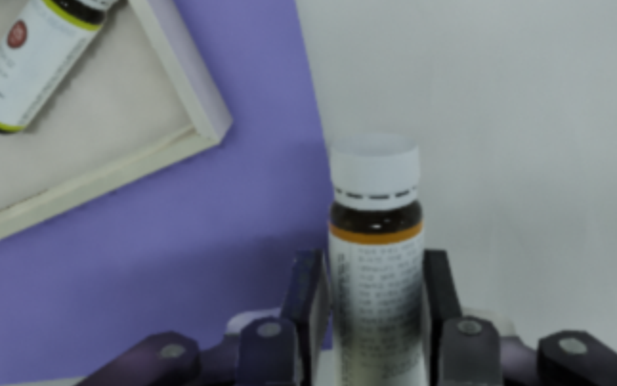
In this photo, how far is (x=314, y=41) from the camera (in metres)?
0.25

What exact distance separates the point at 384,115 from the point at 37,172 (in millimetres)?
149

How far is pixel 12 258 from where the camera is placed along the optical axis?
0.30 metres

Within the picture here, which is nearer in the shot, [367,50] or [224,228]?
[367,50]

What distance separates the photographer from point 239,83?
25.6cm

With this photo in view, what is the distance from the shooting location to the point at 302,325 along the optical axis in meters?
0.14

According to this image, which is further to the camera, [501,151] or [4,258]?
[4,258]

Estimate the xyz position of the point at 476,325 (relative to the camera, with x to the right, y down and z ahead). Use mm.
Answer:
(34, 27, 127)

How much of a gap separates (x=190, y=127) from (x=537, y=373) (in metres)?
0.17

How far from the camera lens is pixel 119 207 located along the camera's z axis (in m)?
0.28

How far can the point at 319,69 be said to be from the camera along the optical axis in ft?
0.82

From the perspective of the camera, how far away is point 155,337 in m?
0.13

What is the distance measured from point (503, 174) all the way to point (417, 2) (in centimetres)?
7.6

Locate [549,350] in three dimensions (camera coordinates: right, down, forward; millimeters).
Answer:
(46, 30, 119)

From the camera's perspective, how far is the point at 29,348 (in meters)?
0.32

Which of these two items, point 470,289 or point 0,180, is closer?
point 470,289

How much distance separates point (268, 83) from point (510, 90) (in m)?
0.10
